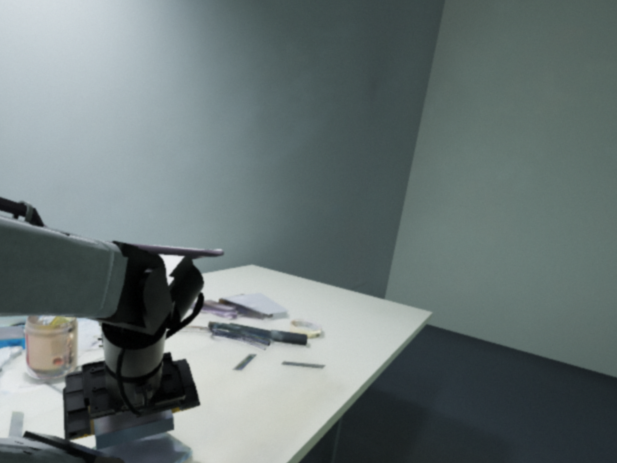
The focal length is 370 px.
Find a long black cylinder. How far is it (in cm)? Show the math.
Location: (290, 337)
Opposite edges: (208, 325), (306, 340)
Size in the image = √((306 − 208)² + (340 − 325)²) = 99 px
Real size ≈ 24.3 cm
Distance = focal length × real size ÷ size in the image = 370 × 24.3 ÷ 99 = 90.8 cm
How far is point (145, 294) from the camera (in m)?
0.28
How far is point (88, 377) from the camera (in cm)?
40.0
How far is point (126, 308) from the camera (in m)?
0.28
